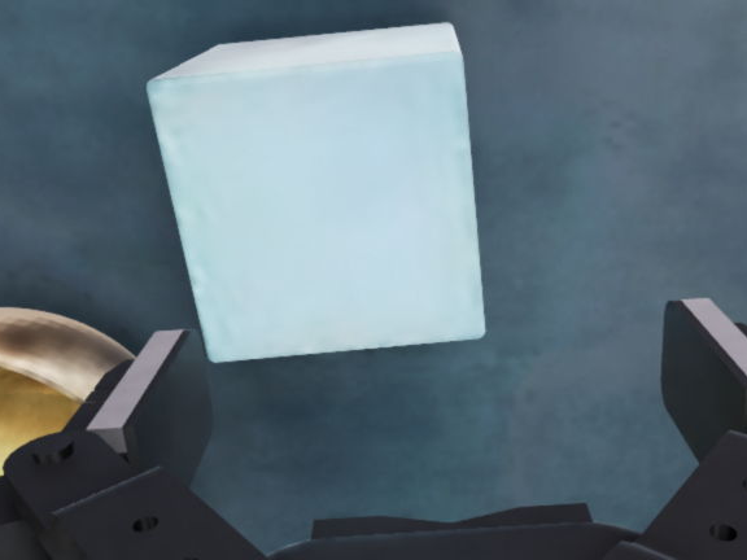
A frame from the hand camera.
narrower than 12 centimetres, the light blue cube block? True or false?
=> True.
